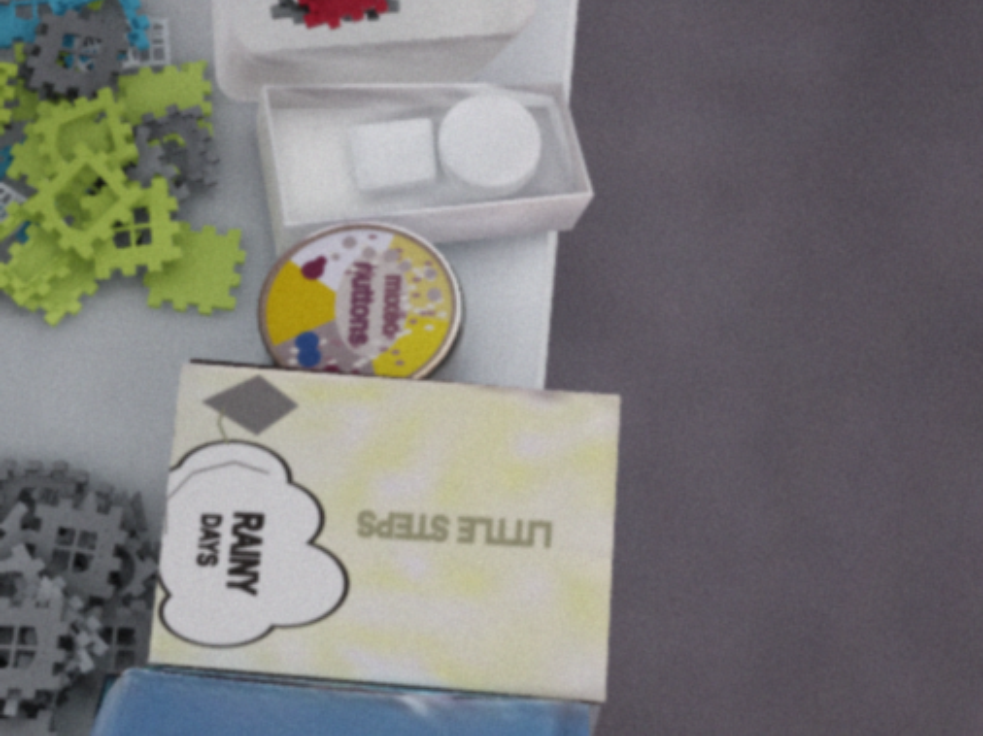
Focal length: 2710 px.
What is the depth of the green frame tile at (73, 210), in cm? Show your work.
True size ≈ 5.2 cm
Endpoints: (50, 234), (116, 169)
Size in the image = sqrt((116 - 50)^2 + (234 - 169)^2) = 93 px
Distance = focal length * true size / size in the image = 2710 * 5.2 / 93 = 151.5 cm
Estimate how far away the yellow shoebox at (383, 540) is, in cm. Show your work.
True size ≈ 22.7 cm
Endpoints: (165, 516), (611, 566)
Size in the image = sqrt((611 - 165)^2 + (566 - 516)^2) = 449 px
Distance = focal length * true size / size in the image = 2710 * 22.7 / 449 = 137.0 cm
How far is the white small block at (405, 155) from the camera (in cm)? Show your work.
True size ≈ 4.6 cm
Endpoints: (353, 161), (434, 153)
Size in the image = sqrt((434 - 353)^2 + (161 - 153)^2) = 81 px
Distance = focal length * true size / size in the image = 2710 * 4.6 / 81 = 153.9 cm
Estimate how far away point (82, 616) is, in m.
1.410
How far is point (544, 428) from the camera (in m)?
1.399
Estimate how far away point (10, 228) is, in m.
1.513
